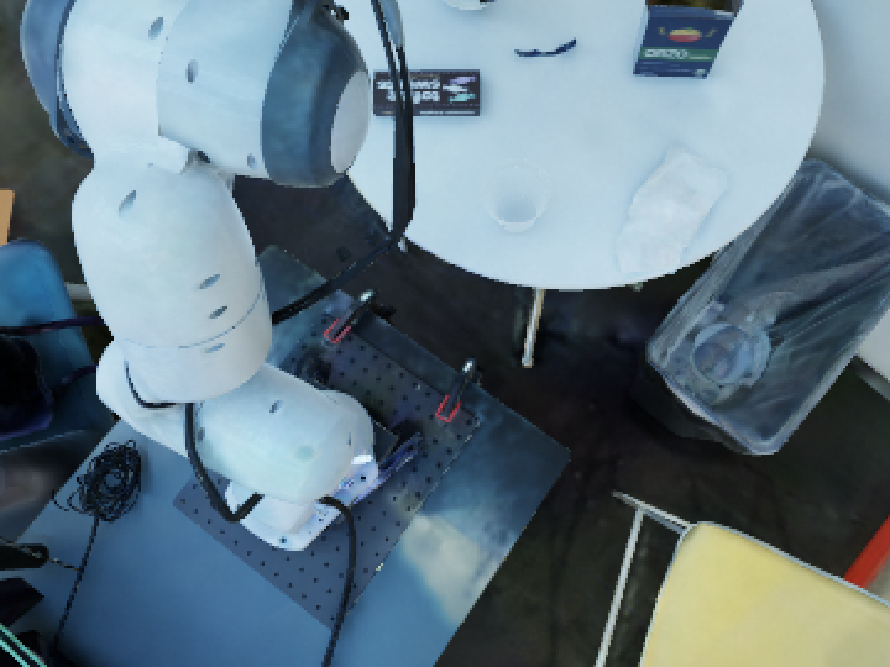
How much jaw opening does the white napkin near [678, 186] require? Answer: 9.8 cm
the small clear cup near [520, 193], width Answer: 10.2 cm
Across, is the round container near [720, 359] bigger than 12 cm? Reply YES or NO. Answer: YES
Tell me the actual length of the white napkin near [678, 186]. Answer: 19.3 cm
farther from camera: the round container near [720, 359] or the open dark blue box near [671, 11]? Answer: The round container
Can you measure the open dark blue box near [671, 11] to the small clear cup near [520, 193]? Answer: 30.2 cm
